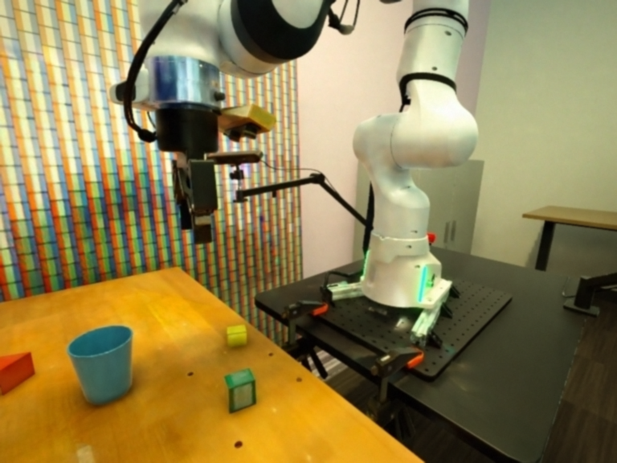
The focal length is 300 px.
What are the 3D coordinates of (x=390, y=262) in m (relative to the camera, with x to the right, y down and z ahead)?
(0.167, 0.063, 0.613)

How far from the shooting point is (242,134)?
17.83 inches

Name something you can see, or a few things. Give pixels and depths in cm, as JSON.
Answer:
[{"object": "blue cup", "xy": [105, 363], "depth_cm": 39.9}, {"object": "yellow box", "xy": [240, 331], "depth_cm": 54.8}, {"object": "red triangular block", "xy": [19, 370], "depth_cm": 44.9}, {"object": "green box", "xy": [246, 391], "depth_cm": 41.0}]

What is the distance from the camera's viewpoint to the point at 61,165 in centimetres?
78.8

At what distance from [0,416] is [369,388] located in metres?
1.37

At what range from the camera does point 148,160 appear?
0.92 m

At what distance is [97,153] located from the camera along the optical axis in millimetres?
835

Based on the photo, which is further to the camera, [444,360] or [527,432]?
[444,360]

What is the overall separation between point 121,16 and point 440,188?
67.26 inches

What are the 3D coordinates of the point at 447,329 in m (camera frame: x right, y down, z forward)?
(0.280, 0.198, 0.601)

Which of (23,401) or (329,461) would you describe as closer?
(329,461)

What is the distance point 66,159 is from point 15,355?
546 mm

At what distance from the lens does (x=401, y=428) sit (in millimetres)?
766

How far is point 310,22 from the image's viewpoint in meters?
0.32

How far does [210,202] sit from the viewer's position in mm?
349

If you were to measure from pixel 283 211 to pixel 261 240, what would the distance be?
0.16 m

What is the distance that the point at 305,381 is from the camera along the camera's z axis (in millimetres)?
469

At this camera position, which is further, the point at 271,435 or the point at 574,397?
the point at 574,397
